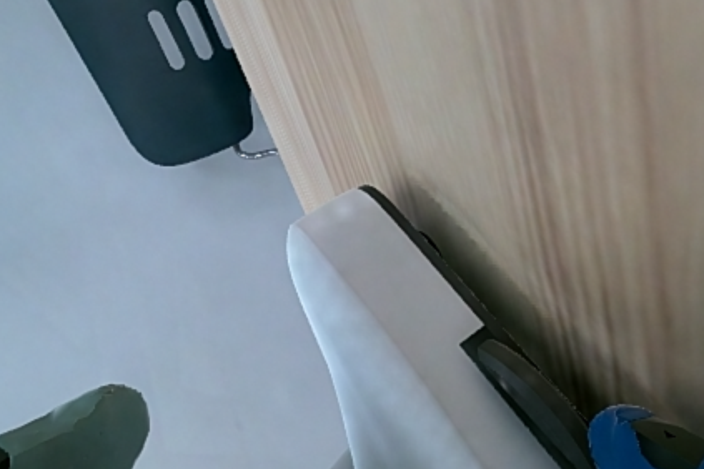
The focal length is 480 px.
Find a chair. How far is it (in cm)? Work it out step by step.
Pixel: (202, 100)
Endpoints: (83, 60), (206, 7)
Size in pixels = √((206 - 83)² + (60 - 7)²) = 134 px
Physical size ≈ 23.5 cm
Distance = focal length · physical size / size in pixels = 480 · 23.5 / 134 = 84.2 cm
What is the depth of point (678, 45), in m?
0.07
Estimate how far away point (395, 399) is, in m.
0.13
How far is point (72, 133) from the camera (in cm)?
102.7
